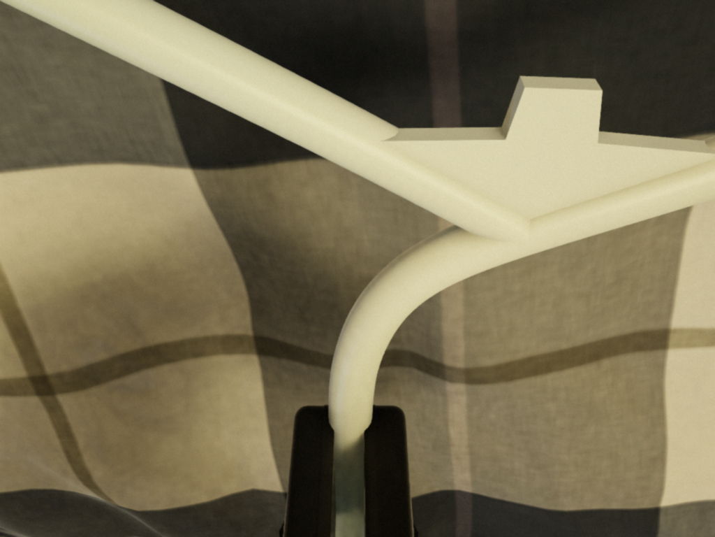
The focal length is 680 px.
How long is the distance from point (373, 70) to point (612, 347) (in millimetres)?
130

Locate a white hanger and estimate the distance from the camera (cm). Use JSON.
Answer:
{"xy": [577, 166], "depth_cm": 7.6}

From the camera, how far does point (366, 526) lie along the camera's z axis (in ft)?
0.303

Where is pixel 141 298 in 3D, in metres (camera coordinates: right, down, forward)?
(-0.070, 0.010, 0.220)

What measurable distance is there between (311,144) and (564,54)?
4.10 inches

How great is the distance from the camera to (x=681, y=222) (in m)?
0.205

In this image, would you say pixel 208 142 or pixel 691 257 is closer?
pixel 208 142

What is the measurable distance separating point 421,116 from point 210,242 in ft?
0.260

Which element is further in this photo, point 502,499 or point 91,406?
point 502,499

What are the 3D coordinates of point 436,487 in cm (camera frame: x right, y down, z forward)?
(3.1, 8.5, 26.7)

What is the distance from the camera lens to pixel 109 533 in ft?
1.045

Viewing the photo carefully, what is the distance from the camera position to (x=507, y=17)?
148mm

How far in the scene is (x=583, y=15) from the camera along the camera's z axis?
0.495ft

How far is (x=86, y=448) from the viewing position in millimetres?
241

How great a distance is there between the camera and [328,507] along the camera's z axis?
0.095 meters

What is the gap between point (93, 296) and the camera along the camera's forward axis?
0.707ft

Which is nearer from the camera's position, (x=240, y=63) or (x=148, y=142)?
(x=240, y=63)

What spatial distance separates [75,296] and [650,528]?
22.9 centimetres
